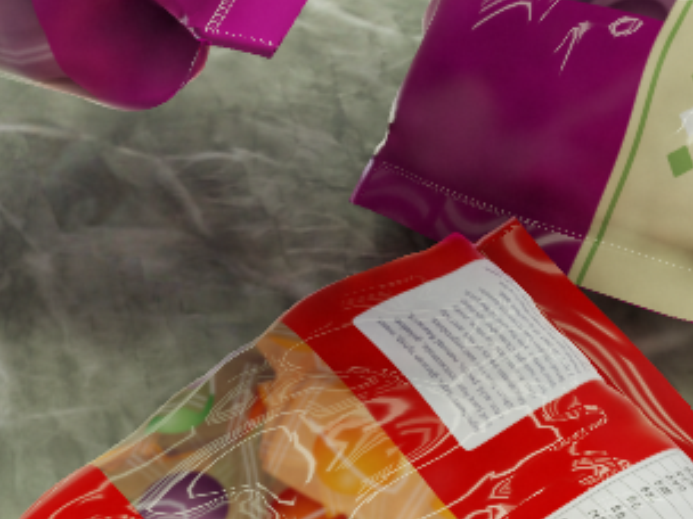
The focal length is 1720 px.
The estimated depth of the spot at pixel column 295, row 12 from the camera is 27.7 centimetres.
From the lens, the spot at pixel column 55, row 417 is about 45.1 centimetres away.
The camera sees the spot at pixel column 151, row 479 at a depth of 38.2 centimetres.
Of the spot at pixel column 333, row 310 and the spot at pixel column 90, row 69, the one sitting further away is the spot at pixel column 333, row 310.
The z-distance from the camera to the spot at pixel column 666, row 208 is 42.3 centimetres.
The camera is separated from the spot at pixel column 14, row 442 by 44.8 centimetres.
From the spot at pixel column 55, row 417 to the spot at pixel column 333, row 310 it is 9.8 centimetres.
